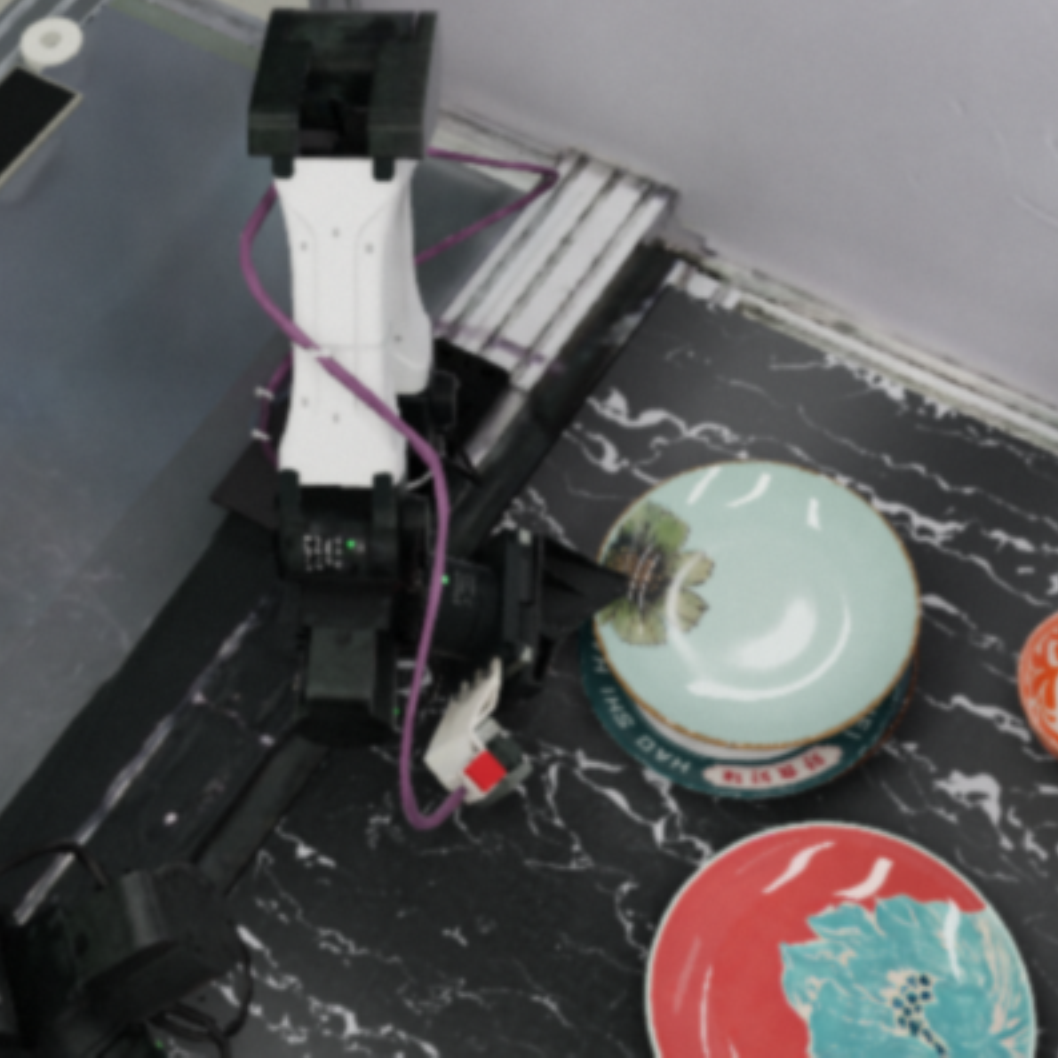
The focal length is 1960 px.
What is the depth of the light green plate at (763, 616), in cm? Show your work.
Physical size ≈ 18.8 cm
Opposite edges: (608, 606), (918, 606)
Size in the image = 918 − 608 = 310 px
Distance = focal length × physical size ÷ size in the image = 1960 × 18.8 ÷ 310 = 118.9 cm
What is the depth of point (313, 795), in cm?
123.4
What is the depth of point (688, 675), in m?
1.20
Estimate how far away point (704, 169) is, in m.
1.45
